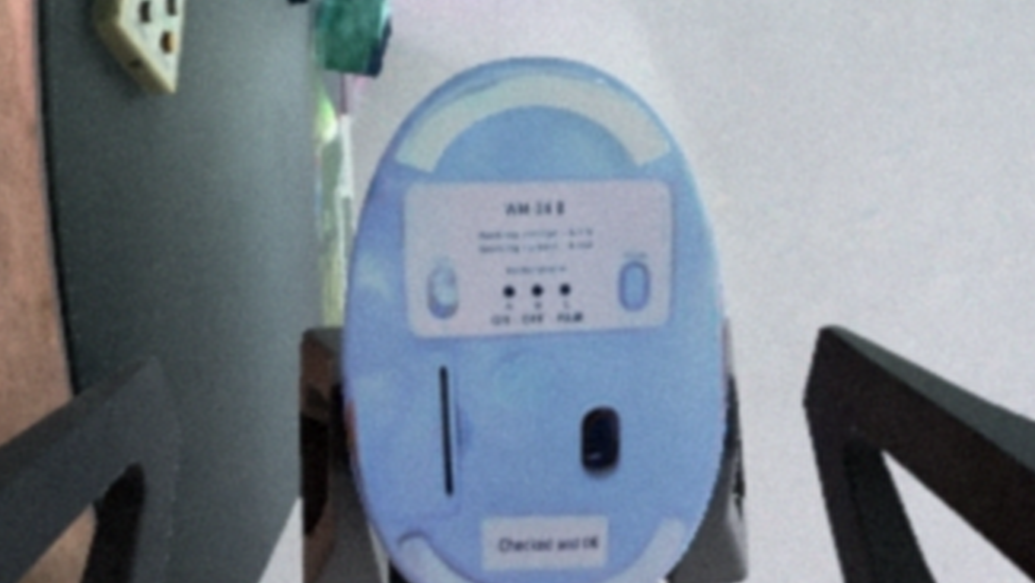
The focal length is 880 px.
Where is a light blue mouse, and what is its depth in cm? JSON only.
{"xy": [492, 348], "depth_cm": 13.4}
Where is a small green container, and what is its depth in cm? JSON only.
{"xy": [367, 33], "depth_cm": 60.2}
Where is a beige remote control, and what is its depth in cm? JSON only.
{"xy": [135, 17], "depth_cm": 24.9}
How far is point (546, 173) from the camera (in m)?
0.129
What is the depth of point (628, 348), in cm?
13.5
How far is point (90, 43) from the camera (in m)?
0.244
